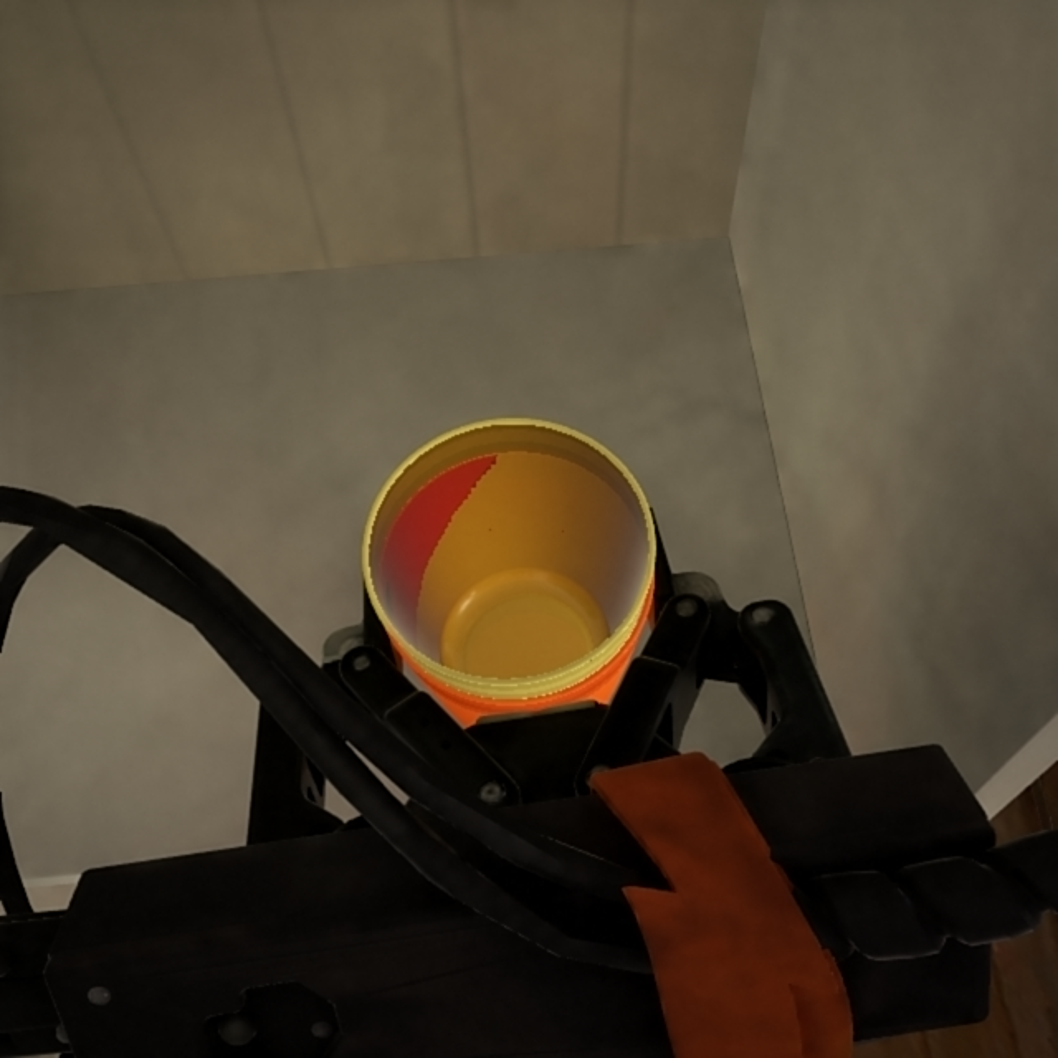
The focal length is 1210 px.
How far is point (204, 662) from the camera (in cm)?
43.9
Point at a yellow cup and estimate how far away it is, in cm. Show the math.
Pixel: (448, 543)
Edges: (370, 511), (642, 602)
Span in the image = sqrt((642 - 370)**2 + (602 - 511)**2) = 287 px
Real span ~ 7.9 cm
Distance from the camera = focal length * real span / span in the image = 1210 * 7.9 / 287 = 33.3 cm
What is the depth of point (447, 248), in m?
0.525
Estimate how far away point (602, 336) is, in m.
0.504
